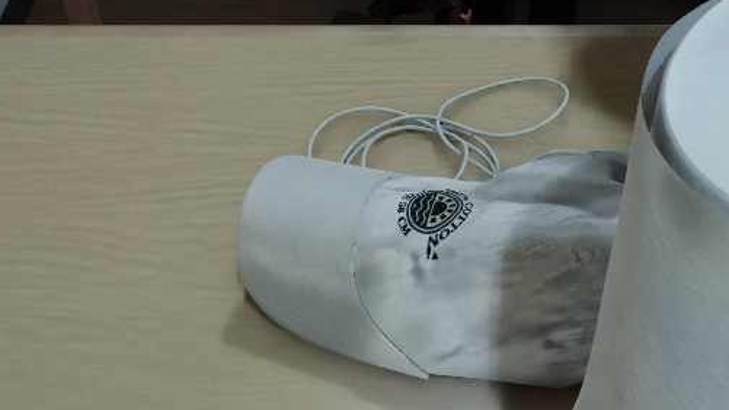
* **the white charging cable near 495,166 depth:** 723 millimeters
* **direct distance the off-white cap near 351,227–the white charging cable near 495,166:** 174 millimeters
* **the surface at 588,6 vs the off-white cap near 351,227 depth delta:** 1670 millimeters
